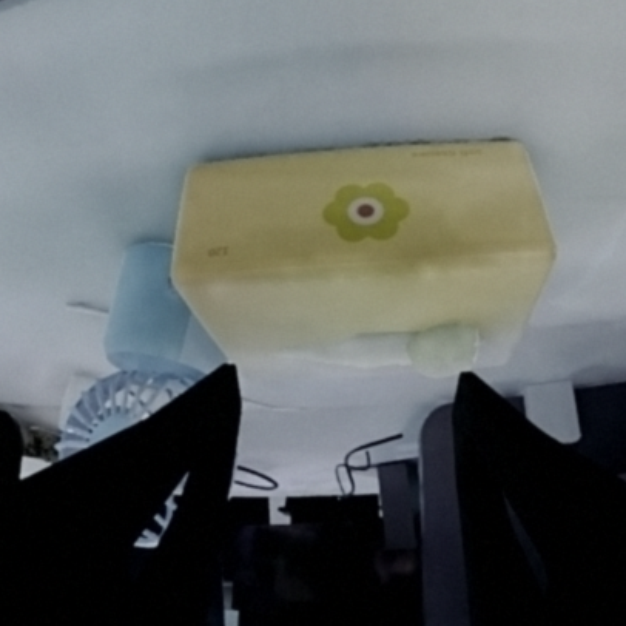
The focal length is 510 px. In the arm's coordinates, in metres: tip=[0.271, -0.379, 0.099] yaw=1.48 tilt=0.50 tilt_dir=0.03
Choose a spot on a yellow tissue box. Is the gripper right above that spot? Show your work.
Yellow tissue box: at (276, 232)
Spot straight below the gripper: (339, 106)
Gap right in the image ≈ -0.021 m
Gap up in the image ≈ -0.019 m
Image right, in the arm's axes = (cos(yaw), sin(yaw)) = (cos(1.48), sin(1.48)) = (0.091, 0.996)
Image up, in the arm's axes = (-sin(yaw), cos(yaw)) = (-0.996, 0.091)
Move = gap right · image right + gap up · image up = -0.021 · (0.091, 0.996) + (-0.019) · (-0.996, 0.091) = (0.017, -0.023) m
Target = tip + move = (0.271, -0.379) + (0.017, -0.023) = (0.288, -0.402) m
Length of the move = √(0.017² + (-0.023)²) = 0.029 m
Lined up (within 0.02 m)? 0.029 ≥ 0.02, so no
